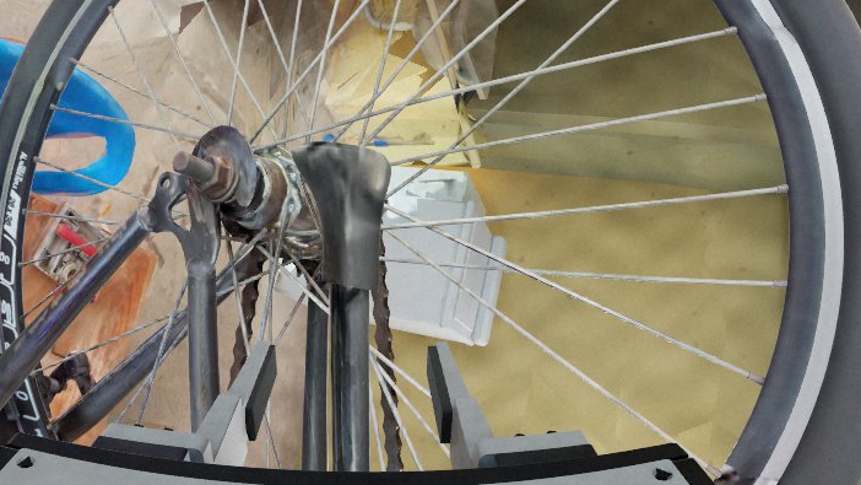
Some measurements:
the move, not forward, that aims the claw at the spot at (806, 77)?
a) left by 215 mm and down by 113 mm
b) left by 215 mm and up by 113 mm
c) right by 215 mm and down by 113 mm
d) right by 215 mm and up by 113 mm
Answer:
d
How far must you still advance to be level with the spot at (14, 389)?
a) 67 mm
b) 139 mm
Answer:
a
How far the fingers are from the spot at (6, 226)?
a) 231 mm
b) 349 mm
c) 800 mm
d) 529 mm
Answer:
b
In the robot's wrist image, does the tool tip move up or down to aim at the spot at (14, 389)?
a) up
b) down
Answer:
b
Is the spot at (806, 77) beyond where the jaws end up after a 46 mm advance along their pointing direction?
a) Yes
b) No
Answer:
b
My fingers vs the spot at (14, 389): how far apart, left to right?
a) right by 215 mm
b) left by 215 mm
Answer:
b
